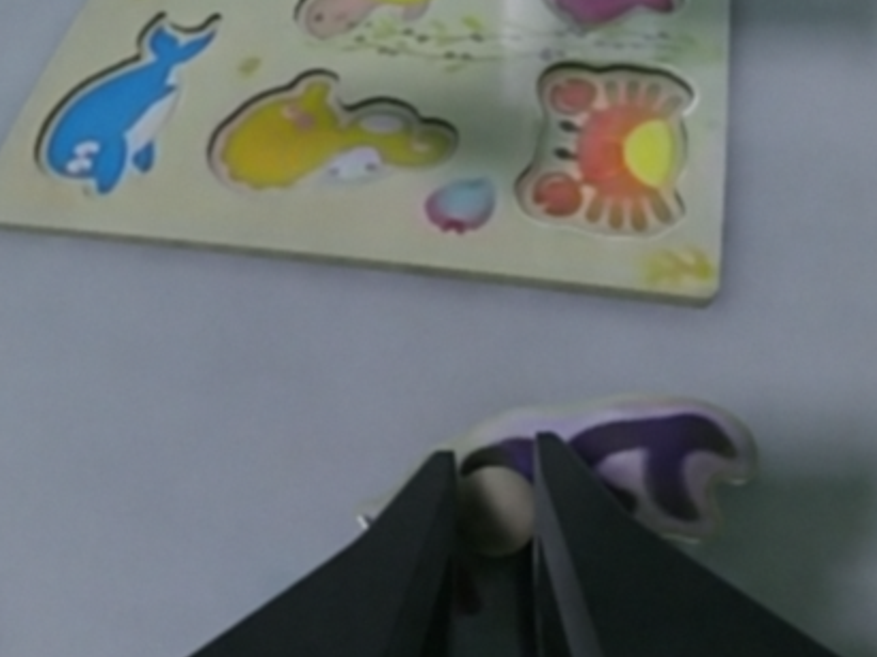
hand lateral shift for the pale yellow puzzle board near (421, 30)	2 cm left
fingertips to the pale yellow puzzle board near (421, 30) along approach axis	17 cm
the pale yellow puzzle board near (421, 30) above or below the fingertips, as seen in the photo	above
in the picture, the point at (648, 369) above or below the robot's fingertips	above
